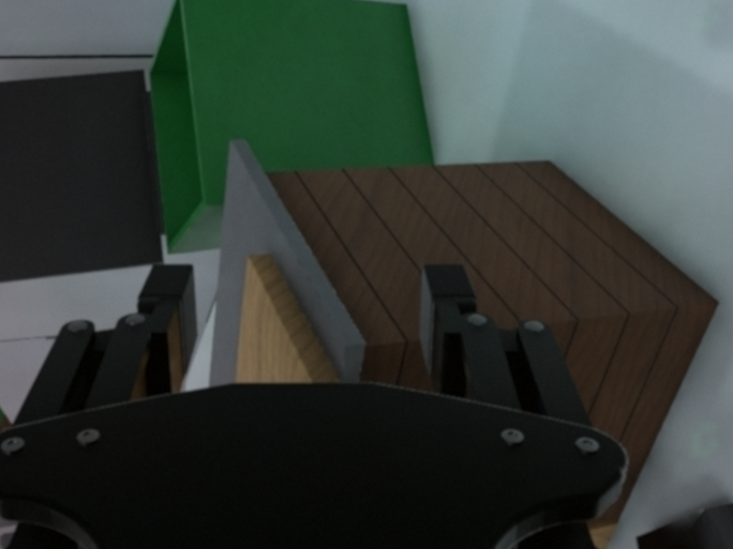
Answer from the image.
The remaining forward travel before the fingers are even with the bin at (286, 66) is 21.3cm.
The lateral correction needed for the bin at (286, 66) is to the left.
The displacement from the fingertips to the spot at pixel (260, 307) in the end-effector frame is 1.4cm to the left, 1.9cm down and 3.6cm forward.
